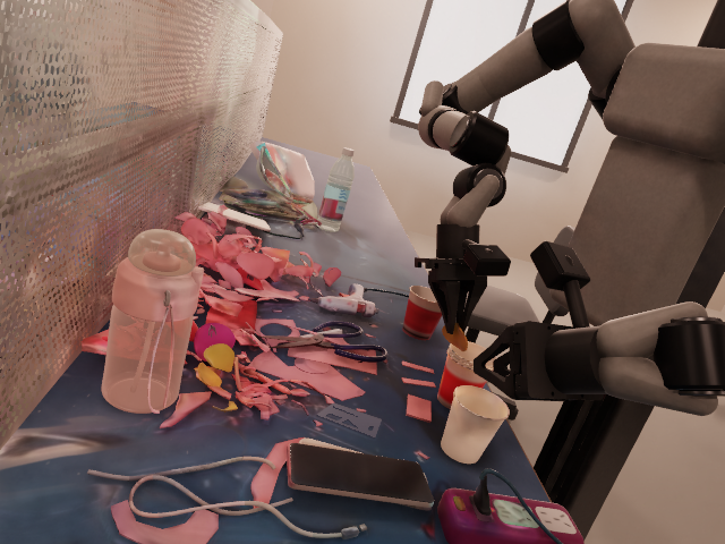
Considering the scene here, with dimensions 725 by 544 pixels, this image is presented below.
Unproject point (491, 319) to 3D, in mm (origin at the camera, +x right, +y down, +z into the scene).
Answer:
(472, 173, 2049)

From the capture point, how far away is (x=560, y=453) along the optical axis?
1.022 meters

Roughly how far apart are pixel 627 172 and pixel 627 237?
3.81 inches

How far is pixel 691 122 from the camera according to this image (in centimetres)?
71.8

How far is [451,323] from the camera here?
0.739m

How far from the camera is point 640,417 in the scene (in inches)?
38.74

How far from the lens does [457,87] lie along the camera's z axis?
0.965 m

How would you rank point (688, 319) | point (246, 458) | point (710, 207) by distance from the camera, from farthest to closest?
point (710, 207)
point (246, 458)
point (688, 319)

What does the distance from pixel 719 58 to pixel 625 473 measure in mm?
1979

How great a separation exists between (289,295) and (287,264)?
11.5 cm

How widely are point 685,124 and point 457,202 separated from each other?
1.014 feet

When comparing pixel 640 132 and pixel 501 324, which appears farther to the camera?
pixel 501 324

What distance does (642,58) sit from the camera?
2.583 feet

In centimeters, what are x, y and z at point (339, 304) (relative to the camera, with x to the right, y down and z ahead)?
(-4.2, 5.9, 101.7)

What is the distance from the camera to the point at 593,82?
35.16 inches

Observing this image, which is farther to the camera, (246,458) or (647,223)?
(647,223)

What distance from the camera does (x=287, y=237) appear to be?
4.519 feet
